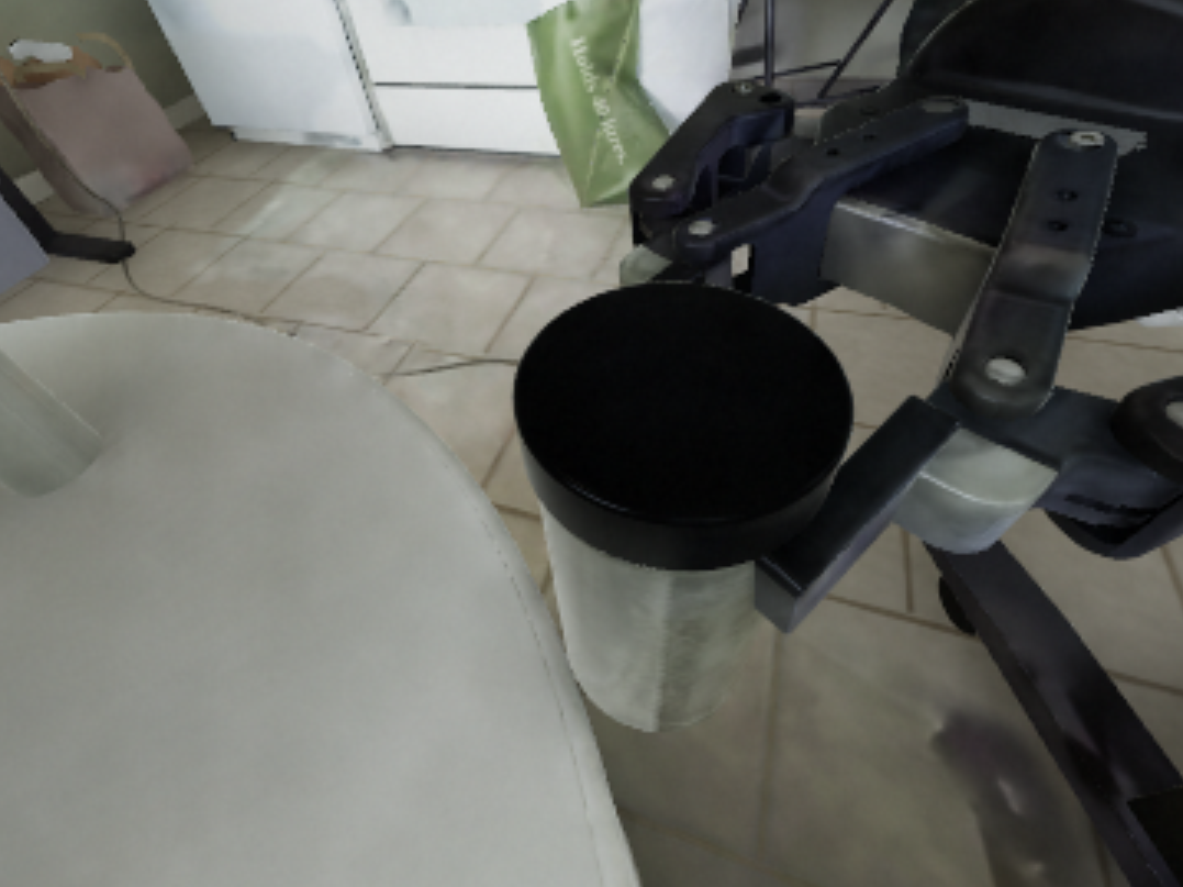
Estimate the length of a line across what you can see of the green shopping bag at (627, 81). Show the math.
True size ≈ 47.7 cm
Edges: (542, 105), (731, 53)
Size in pixels = sqrt((731 - 542)^2 + (105 - 53)^2) = 196 px
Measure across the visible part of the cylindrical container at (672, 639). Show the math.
True size ≈ 3.5 cm
Edges: (560, 609), (747, 659)
Size in pixels = sqrt((747 - 560)^2 + (659 - 609)^2) = 194 px
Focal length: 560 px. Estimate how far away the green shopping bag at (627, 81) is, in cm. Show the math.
Depth = focal length * true size / size in pixels = 560 * 47.7 / 196 = 136.3 cm
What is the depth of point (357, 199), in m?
1.693
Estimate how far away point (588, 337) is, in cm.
8.2
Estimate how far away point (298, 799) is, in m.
0.130
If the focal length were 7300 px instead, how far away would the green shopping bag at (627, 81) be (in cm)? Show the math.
Depth = focal length * true size / size in pixels = 7300 * 47.7 / 196 = 1776.6 cm
